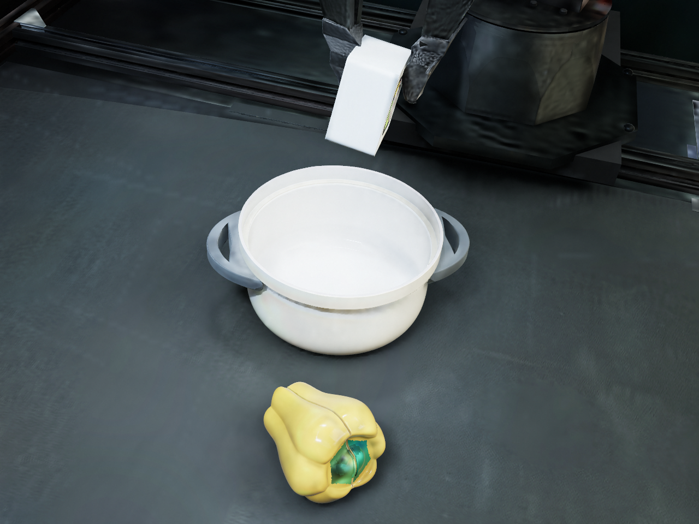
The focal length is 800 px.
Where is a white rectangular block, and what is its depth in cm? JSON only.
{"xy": [378, 67], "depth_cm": 31.5}
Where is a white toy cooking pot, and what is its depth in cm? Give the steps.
Pixel: (292, 234)
Edge pixels: (259, 187), (415, 319)
Apparent size = sqrt((415 - 259)**2 + (319 - 187)**2) = 204 px
Actual size ~ 12.3 cm
Depth = focal length * actual size / apparent size = 800 * 12.3 / 204 = 48.2 cm
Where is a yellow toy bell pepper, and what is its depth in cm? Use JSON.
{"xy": [363, 441], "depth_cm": 38.0}
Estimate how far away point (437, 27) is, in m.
0.32
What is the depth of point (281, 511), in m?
0.39
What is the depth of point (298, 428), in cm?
37.1
